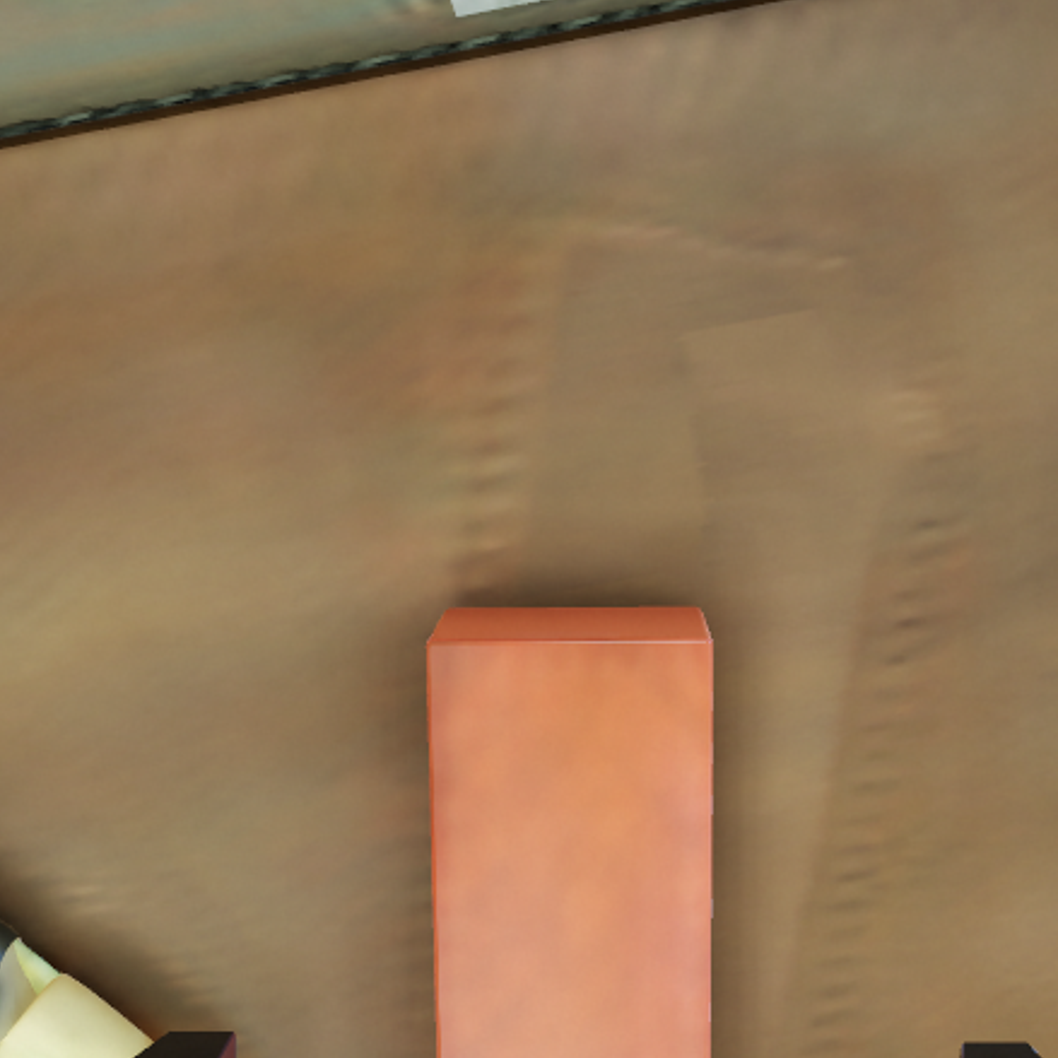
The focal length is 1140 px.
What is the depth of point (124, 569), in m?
0.12
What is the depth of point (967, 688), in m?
0.13
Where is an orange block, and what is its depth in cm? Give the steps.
Pixel: (591, 1013)
Edge pixels: (433, 924), (710, 924)
Size in pixels = 710 - 433 = 277 px
Physical size ~ 2.8 cm
Depth = focal length * physical size / size in pixels = 1140 * 2.8 / 277 = 11.5 cm
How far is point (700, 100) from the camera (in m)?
0.12
